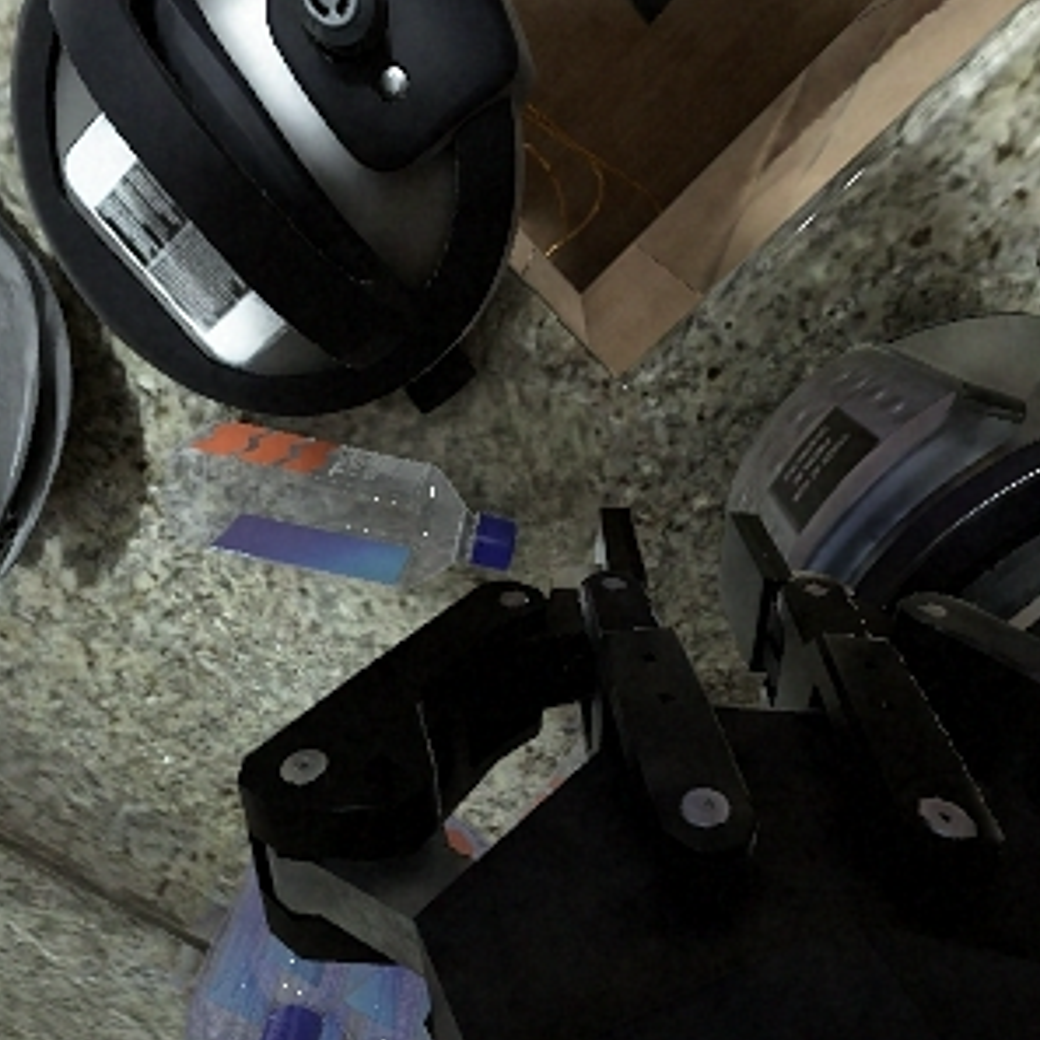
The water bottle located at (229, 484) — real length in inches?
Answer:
6.4
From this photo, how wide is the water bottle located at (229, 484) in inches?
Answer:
2.8
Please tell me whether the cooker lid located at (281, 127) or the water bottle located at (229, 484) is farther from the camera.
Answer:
water bottle
